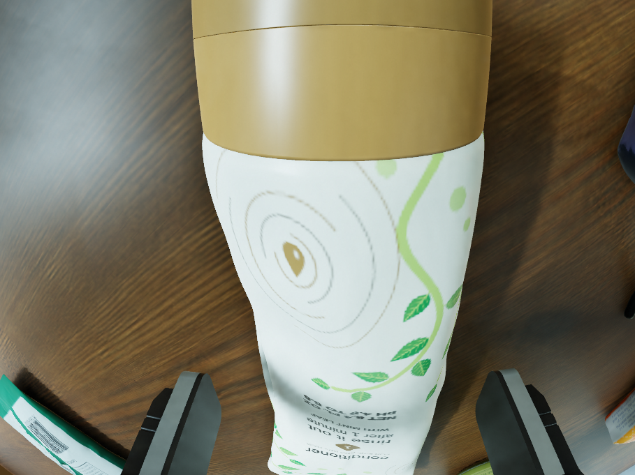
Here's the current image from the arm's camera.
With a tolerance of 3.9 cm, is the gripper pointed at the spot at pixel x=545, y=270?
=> no
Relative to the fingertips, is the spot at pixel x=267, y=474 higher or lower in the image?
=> lower
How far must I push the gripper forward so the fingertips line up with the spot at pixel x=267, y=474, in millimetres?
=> 27 mm
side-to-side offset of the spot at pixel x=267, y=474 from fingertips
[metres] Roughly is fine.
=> left by 0.05 m
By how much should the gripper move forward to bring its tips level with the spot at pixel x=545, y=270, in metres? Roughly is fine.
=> 0.02 m
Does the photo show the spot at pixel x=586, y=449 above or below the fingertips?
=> below
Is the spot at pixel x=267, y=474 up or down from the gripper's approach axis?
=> down
